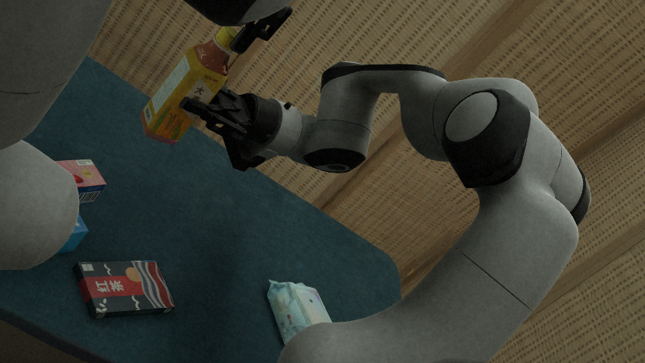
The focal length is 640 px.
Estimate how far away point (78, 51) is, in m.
0.381
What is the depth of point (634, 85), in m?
1.951
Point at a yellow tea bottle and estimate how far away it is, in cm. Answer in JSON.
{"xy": [164, 107], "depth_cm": 95.1}
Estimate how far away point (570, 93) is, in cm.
192.1
